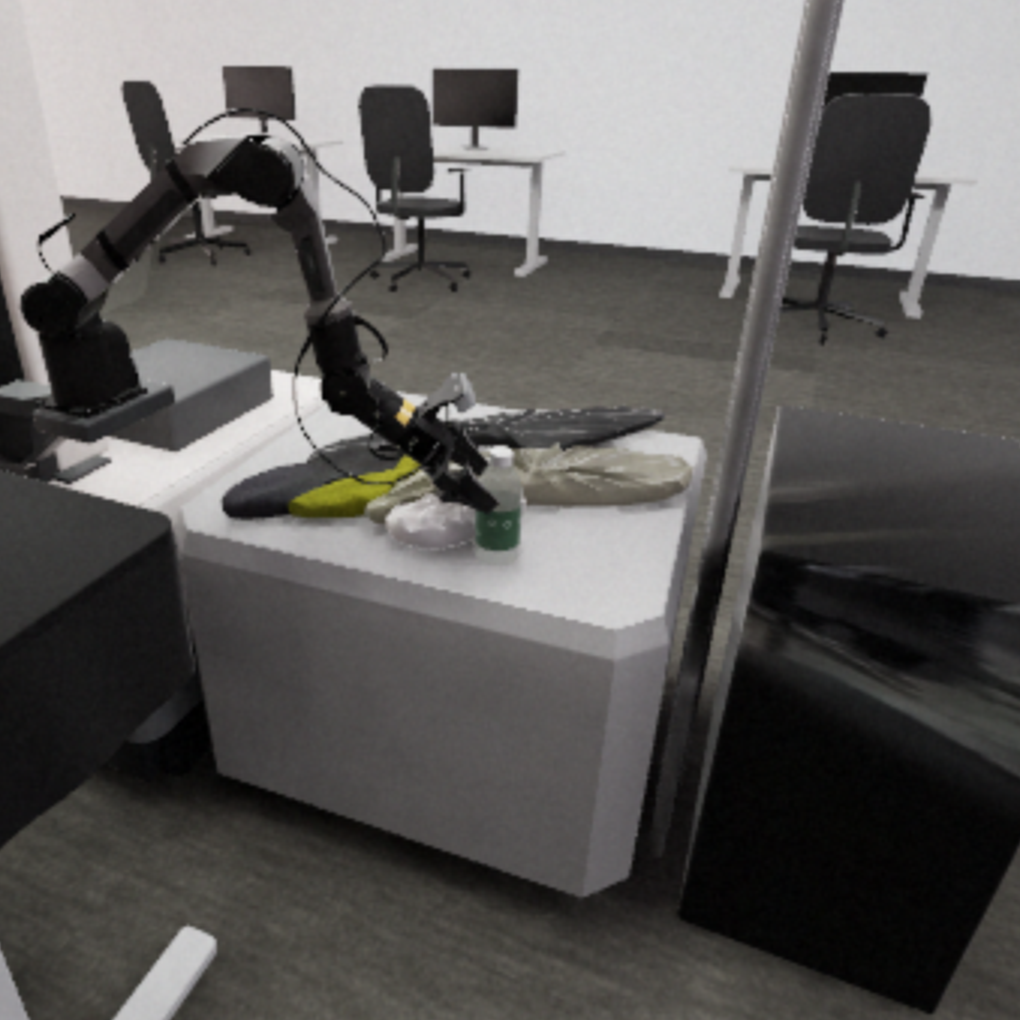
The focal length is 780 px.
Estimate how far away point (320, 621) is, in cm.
108.5
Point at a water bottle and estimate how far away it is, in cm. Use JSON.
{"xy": [503, 522], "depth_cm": 101.2}
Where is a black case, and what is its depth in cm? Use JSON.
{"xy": [883, 783], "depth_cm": 94.7}
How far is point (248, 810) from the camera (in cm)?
135.6
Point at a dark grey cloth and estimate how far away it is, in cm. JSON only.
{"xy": [272, 494], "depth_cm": 113.5}
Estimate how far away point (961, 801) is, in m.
0.916
